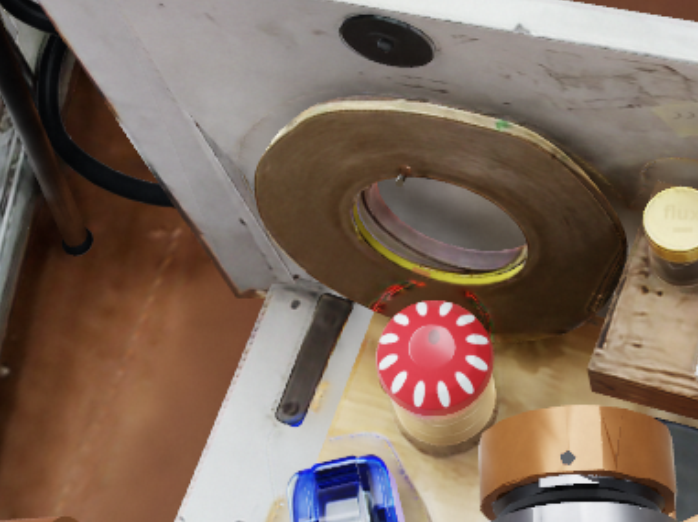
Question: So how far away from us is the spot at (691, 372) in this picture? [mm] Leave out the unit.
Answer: 675

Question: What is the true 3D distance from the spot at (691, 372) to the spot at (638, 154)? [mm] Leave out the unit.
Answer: 96

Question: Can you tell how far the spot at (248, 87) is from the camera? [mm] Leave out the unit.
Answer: 785

